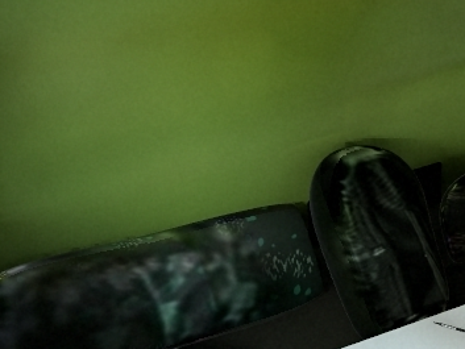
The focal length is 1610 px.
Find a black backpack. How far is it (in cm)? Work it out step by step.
Position in the image: (391, 271)
Edges: (322, 254), (430, 218)
Size in pixels = √((430 - 322)² + (254 - 218)²) = 114 px
True size ≈ 32.1 cm
Distance from the camera = focal length · true size / size in pixels = 1610 · 32.1 / 114 = 453.3 cm
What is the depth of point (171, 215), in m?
4.528
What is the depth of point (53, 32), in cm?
390.5
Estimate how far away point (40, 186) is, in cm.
424.8
